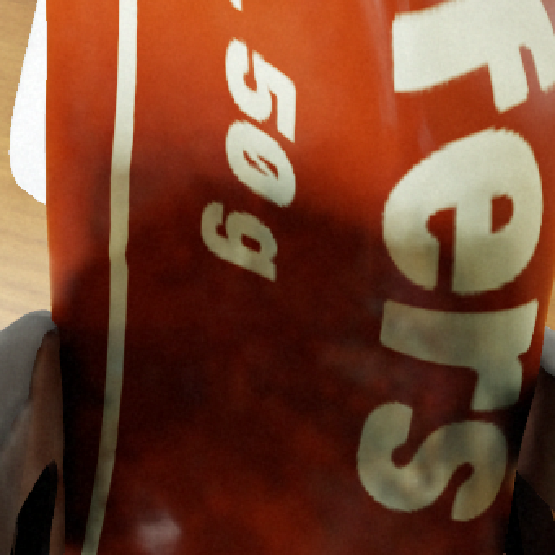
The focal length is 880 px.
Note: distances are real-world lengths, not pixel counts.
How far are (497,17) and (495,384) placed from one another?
2.4 centimetres

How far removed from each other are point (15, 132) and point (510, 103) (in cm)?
15.4

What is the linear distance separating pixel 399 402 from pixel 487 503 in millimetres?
11

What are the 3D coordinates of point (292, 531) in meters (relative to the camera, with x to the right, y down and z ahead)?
(0.001, 0.020, 0.074)

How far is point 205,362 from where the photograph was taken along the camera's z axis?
0.235 feet

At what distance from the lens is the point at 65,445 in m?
0.08

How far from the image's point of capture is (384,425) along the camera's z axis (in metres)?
0.07

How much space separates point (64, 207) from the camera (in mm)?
69

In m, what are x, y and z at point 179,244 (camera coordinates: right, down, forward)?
(-0.007, -0.002, 0.066)

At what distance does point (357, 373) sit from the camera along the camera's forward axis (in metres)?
0.06

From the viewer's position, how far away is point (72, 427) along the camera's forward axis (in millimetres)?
79

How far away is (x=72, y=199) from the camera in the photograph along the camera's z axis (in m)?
0.07

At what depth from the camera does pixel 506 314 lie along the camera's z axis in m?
0.06

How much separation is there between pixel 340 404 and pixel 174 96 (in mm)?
26

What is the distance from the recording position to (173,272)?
6.8cm

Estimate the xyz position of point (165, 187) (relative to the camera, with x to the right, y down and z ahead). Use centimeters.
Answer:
(-0.8, -0.7, 6.4)
